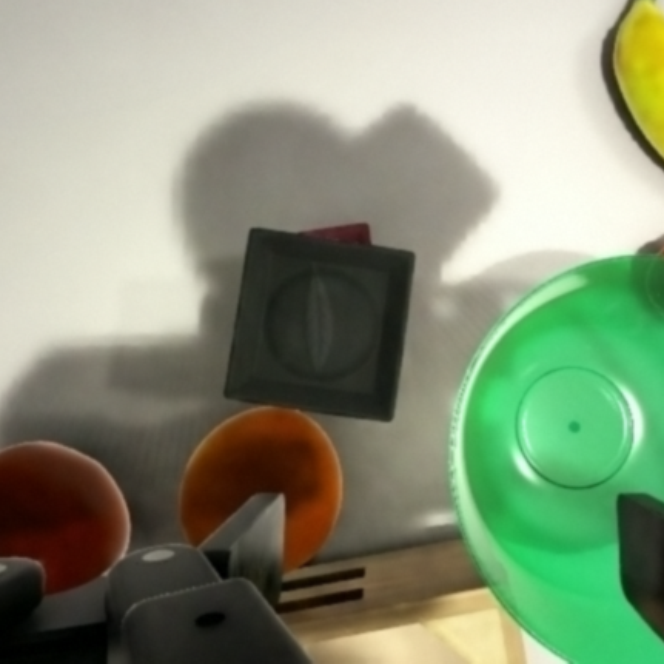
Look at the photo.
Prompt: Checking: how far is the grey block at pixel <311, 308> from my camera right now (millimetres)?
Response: roughly 155 mm

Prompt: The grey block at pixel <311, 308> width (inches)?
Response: roughly 2.1 in

